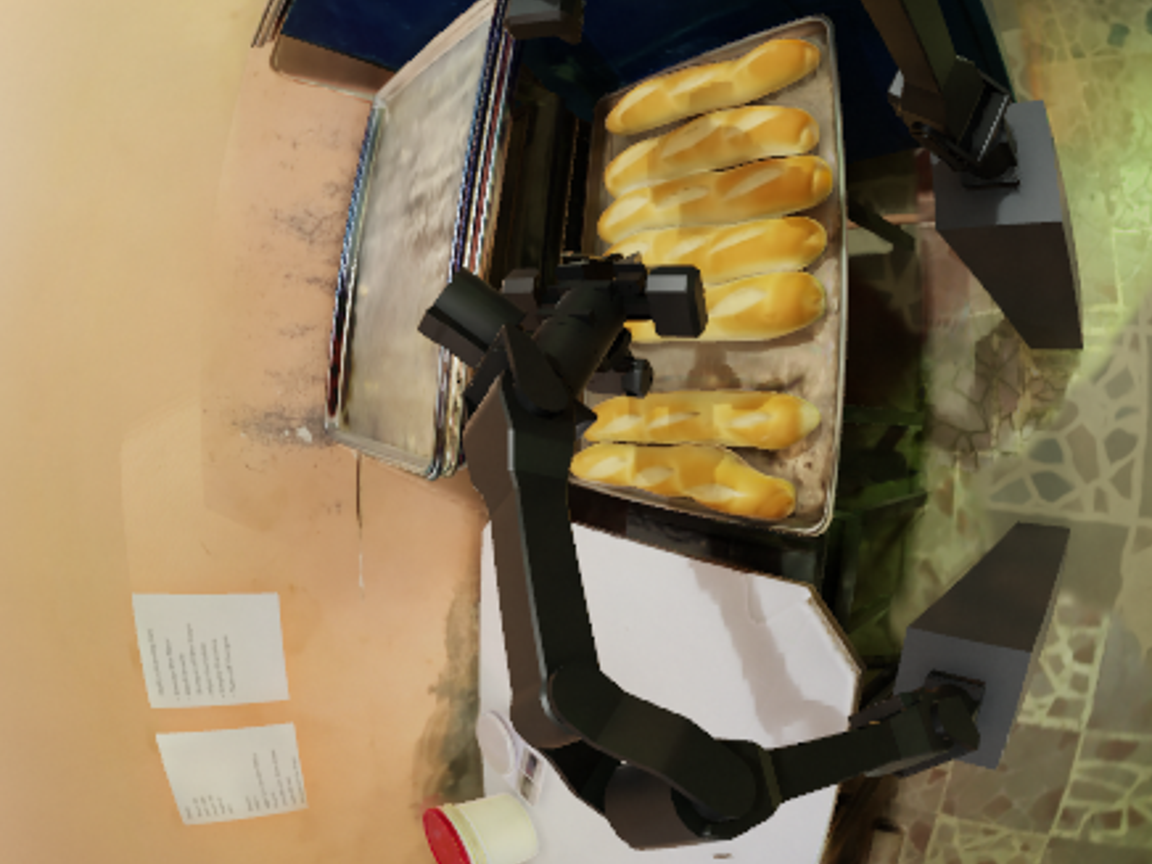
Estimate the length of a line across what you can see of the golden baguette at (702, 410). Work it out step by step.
True span ≈ 6.3 cm
Edge pixels: (702, 391), (702, 443)
Span in the image = 443 - 391 = 52 px
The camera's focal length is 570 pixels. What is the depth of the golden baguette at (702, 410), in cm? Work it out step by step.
Distance = focal length * true span / span in the image = 570 * 6.3 / 52 = 69.1 cm
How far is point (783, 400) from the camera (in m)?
0.608
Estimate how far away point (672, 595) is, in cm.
75.2
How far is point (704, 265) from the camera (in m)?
0.682
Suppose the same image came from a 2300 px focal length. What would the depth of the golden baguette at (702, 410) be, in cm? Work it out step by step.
Distance = focal length * true span / span in the image = 2300 * 6.3 / 52 = 278.7 cm
